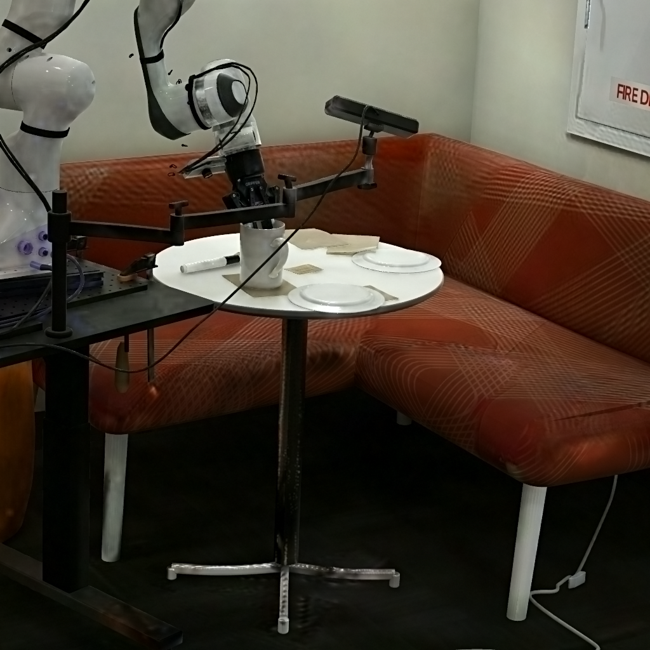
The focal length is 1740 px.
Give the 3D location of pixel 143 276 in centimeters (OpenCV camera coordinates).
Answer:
(-44.1, -11.8, 424.4)

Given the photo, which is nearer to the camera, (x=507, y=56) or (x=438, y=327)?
(x=438, y=327)

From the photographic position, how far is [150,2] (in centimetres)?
323.8

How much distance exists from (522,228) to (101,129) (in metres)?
1.07

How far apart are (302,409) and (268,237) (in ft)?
1.48

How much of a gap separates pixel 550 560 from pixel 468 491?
0.42 metres

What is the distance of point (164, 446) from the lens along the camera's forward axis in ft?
14.91

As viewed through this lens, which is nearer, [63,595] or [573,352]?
[63,595]

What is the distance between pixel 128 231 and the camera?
290.2cm

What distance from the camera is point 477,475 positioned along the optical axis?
444.4 cm

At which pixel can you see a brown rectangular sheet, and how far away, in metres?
(259,294), 3.388 metres

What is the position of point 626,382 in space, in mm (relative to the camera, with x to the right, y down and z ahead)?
(661, 126, 3818)

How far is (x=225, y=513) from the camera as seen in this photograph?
4146 mm

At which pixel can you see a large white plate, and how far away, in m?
[426, 262], 3.641 m

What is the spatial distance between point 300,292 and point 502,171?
1171 millimetres

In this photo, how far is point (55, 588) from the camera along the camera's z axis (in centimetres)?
350.8

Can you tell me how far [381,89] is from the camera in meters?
4.71

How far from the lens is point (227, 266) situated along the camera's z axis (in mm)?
3585

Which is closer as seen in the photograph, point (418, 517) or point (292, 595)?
point (292, 595)
